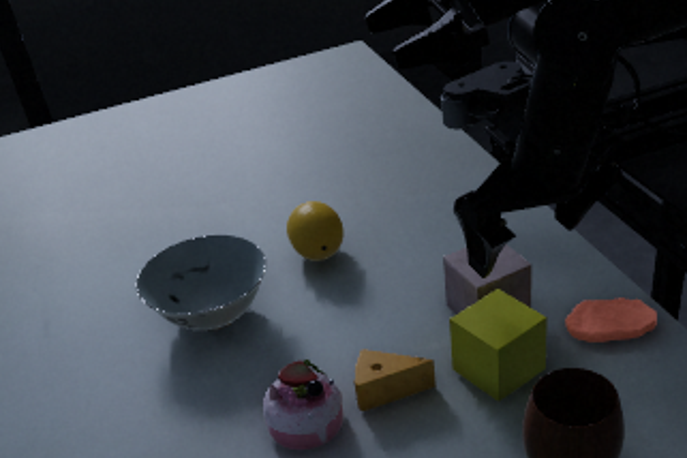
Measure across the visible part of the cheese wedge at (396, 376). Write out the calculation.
Physical size ≈ 7.2 cm
Opposite edges: (353, 381), (433, 372)
Size in pixels = √((433 - 353)² + (381 - 372)²) = 81 px
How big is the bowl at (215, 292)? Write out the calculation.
Physical size ≈ 12.0 cm
Opposite edges: (136, 283), (260, 283)
Size in pixels = 260 - 136 = 124 px
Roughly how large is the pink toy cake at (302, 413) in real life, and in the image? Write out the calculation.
Physical size ≈ 7.4 cm
Opposite edges: (302, 362), (302, 448)
Size in pixels = 448 - 362 = 86 px
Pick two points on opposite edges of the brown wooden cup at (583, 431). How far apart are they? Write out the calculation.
Physical size ≈ 7.4 cm
Opposite edges: (522, 431), (624, 431)
Size in pixels = 624 - 522 = 102 px
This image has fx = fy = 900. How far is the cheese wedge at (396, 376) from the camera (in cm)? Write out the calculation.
Depth = focal length · physical size / size in pixels = 900 · 7.2 / 81 = 80.0 cm
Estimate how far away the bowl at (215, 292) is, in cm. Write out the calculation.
Depth = focal length · physical size / size in pixels = 900 · 12.0 / 124 = 87.1 cm
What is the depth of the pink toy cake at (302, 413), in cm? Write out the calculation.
Depth = focal length · physical size / size in pixels = 900 · 7.4 / 86 = 77.4 cm
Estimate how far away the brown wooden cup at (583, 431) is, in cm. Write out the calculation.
Depth = focal length · physical size / size in pixels = 900 · 7.4 / 102 = 65.3 cm
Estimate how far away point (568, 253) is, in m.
0.936
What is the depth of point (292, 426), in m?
0.746
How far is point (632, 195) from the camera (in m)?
1.064
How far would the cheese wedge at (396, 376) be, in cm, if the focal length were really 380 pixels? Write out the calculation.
Depth = focal length · physical size / size in pixels = 380 · 7.2 / 81 = 33.8 cm
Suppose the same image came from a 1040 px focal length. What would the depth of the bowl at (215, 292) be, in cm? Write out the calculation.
Depth = focal length · physical size / size in pixels = 1040 · 12.0 / 124 = 100.6 cm
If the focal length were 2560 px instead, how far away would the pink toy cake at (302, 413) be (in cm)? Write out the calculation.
Depth = focal length · physical size / size in pixels = 2560 · 7.4 / 86 = 220.3 cm
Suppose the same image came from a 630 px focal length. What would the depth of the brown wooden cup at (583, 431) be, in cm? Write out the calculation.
Depth = focal length · physical size / size in pixels = 630 · 7.4 / 102 = 45.7 cm
